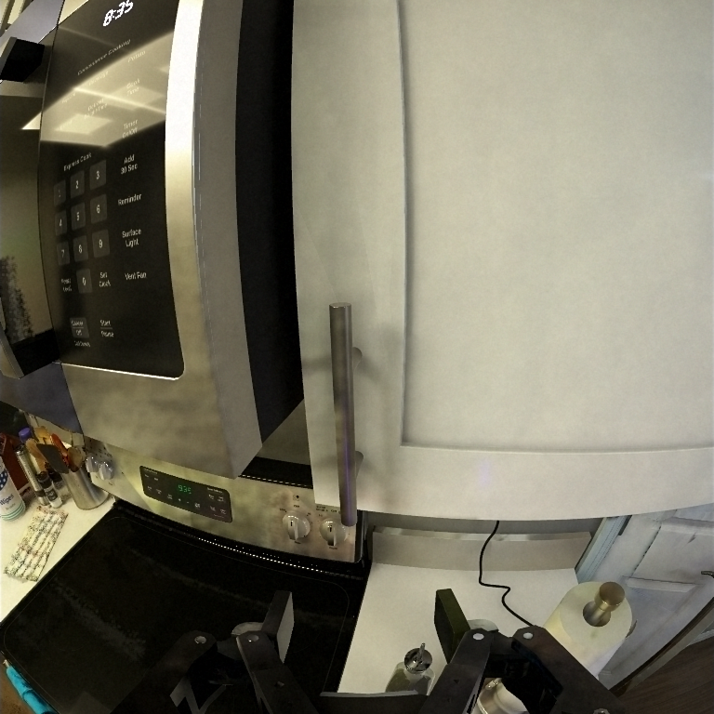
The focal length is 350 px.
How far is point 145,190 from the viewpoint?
0.134 metres

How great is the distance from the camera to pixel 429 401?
0.223m

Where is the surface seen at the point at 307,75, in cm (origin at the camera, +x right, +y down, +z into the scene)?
(-3.0, -16.8, 16.2)

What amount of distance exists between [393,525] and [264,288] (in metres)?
0.647

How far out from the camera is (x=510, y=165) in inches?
6.47

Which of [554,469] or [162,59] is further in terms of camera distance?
[554,469]

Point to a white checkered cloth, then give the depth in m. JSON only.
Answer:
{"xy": [26, 554], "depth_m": 0.542}

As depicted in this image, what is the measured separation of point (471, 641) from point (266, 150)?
10.42 inches

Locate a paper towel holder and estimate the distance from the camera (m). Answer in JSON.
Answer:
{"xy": [606, 600], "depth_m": 0.248}

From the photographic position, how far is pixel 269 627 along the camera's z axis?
10.6 centimetres

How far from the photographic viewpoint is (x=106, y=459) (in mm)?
681

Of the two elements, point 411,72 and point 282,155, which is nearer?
point 411,72

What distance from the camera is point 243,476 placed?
59.2cm

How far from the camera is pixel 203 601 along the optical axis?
57.2 centimetres

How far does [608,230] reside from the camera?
16.2cm

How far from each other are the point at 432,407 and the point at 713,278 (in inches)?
8.93

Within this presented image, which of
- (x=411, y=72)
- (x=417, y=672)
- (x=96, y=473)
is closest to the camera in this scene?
(x=411, y=72)

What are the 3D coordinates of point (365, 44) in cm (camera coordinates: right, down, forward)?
(0.5, -18.3, 14.9)

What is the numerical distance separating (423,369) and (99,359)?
205mm
